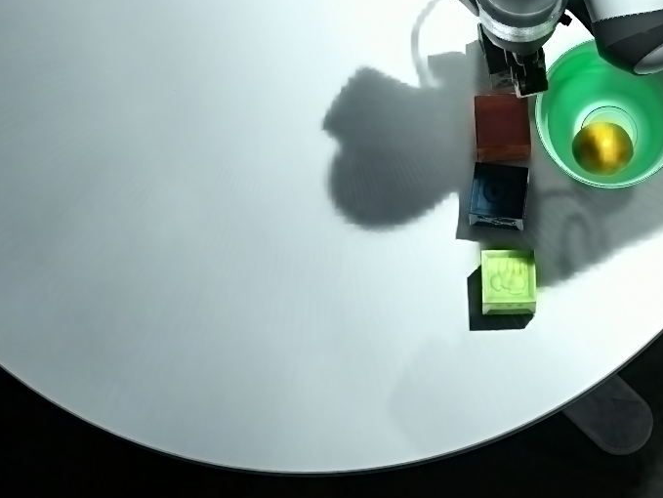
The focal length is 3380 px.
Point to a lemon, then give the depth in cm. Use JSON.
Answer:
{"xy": [610, 157], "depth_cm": 337.0}

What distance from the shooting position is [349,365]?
3.39 m

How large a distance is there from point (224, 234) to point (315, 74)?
0.626 feet

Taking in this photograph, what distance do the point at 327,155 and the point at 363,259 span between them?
114mm

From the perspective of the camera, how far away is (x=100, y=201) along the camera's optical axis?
11.278ft

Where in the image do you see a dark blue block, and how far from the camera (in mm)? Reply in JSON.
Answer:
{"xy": [502, 199], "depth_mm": 3363}

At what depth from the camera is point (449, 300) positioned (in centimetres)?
339.5

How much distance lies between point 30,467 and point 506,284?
3.221 feet

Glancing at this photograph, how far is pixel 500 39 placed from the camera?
3.16 meters

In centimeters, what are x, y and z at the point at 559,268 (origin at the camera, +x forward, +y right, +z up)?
(339.7, 22.9, -1.9)

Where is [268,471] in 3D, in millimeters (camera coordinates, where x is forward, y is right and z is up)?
(3366, -63, -221)

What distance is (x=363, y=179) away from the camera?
11.247 ft

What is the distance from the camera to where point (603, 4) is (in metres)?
3.00

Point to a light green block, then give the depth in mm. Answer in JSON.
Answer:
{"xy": [500, 274], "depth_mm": 3345}

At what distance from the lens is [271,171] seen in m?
3.44

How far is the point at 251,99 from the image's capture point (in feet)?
11.33

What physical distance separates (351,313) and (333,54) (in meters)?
0.27
